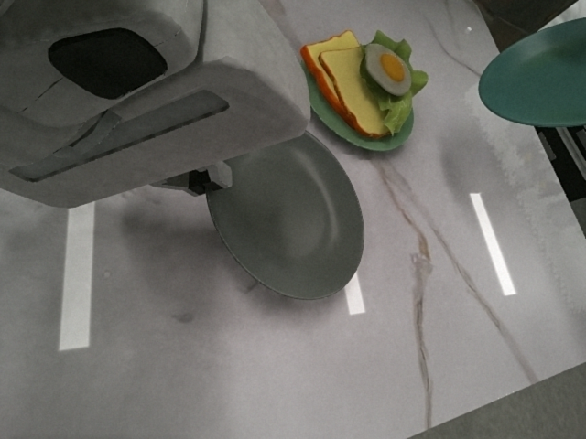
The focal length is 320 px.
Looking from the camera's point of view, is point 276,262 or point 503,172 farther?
point 503,172

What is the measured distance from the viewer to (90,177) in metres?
0.195

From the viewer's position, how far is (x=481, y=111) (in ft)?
1.893

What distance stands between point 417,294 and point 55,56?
383 mm

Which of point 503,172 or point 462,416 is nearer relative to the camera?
point 503,172

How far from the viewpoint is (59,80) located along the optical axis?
10.5cm

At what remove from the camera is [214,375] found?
0.267 m

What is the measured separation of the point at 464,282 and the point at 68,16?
0.455 metres

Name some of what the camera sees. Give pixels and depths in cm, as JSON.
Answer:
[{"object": "bread slice", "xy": [310, 49], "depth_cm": 40.4}]

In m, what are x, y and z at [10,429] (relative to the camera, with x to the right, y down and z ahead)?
(-0.186, 0.138, 0.210)

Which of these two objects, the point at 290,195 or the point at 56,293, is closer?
the point at 56,293

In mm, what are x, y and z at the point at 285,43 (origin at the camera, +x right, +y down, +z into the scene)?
(-4, -85, 155)

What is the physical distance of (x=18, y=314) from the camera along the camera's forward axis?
0.232m

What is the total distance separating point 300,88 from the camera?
0.160 metres

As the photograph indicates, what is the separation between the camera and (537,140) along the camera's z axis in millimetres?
620

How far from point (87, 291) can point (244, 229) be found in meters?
0.132

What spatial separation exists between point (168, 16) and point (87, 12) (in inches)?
0.90

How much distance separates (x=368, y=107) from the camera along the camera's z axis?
41.6 cm
